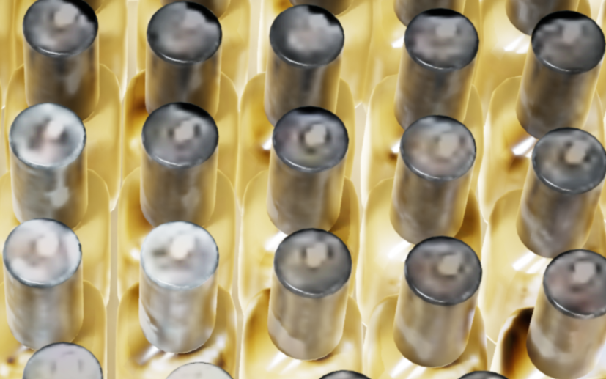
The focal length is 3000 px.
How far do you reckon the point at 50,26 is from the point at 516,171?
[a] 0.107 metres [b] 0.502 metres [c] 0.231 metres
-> [a] 0.107 metres
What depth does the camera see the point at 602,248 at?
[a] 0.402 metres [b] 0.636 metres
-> [b] 0.636 metres
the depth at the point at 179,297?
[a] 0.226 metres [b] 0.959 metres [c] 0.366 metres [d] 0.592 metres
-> [d] 0.592 metres
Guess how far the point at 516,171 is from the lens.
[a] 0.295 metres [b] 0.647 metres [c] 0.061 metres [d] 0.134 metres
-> [b] 0.647 metres
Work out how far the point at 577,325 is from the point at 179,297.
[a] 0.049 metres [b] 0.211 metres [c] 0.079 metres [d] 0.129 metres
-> [c] 0.079 metres
